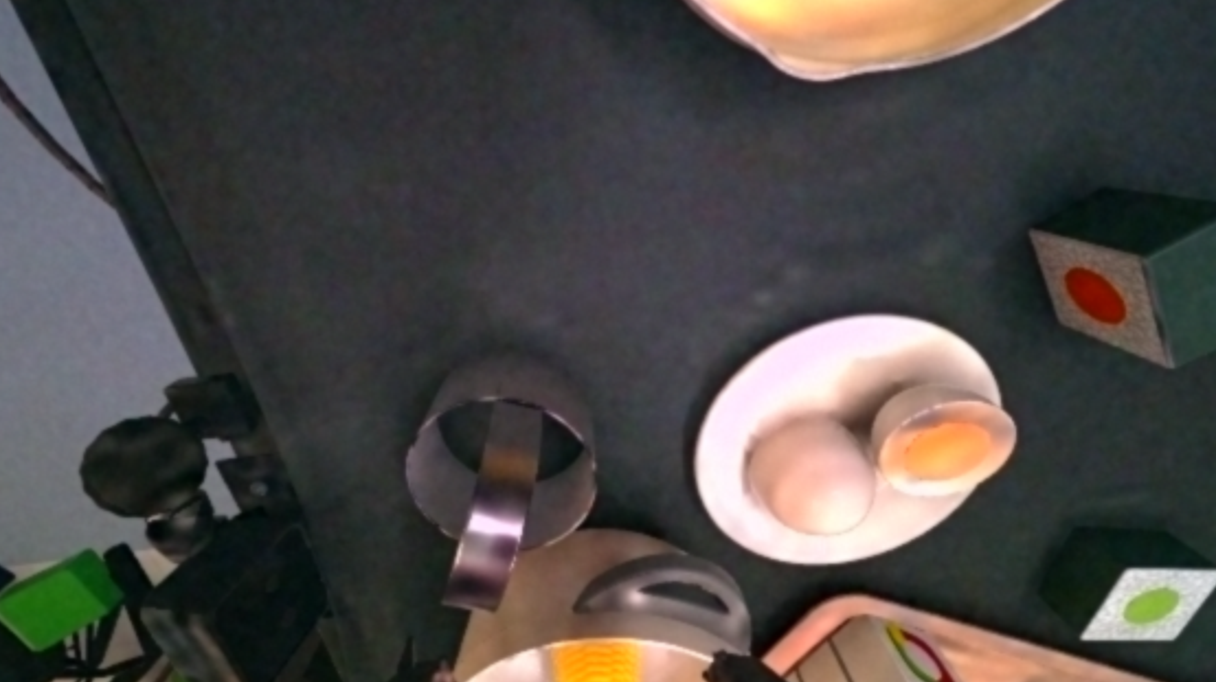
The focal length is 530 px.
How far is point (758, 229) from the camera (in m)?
0.158
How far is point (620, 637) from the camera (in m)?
0.152
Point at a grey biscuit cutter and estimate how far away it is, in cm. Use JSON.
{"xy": [475, 514], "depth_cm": 12.0}
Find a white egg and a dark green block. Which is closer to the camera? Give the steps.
White egg: at (828, 461), depth ~ 16.6 cm
Dark green block: at (1138, 253), depth ~ 12.7 cm
Compare the depths: 12.7 < 16.6
Closer to the camera: dark green block
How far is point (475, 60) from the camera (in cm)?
14.1
